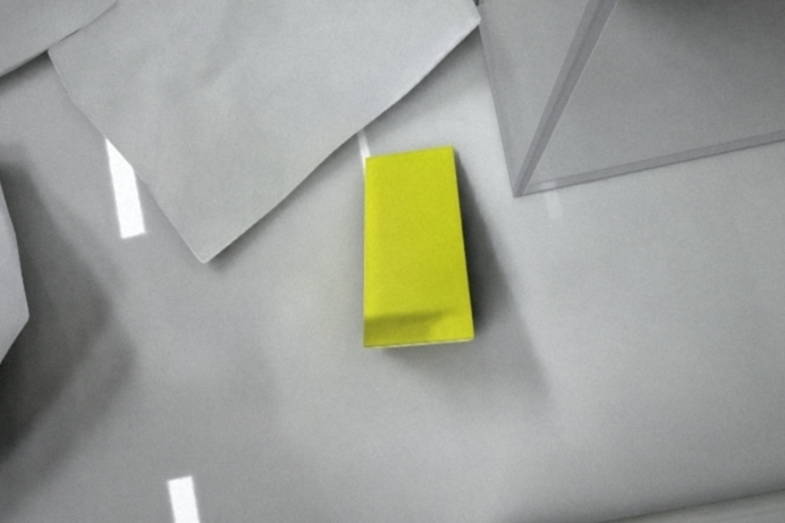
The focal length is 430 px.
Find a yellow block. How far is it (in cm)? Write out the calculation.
Position in the image: (405, 207)
Edges: (364, 251), (463, 243)
Size in the image = sqrt((463 - 364)^2 + (251 - 243)^2) = 99 px
True size: about 2.9 cm
Depth = focal length * true size / size in the image = 430 * 2.9 / 99 = 12.6 cm
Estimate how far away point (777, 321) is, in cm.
12.7
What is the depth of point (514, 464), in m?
0.135
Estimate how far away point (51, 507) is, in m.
0.155
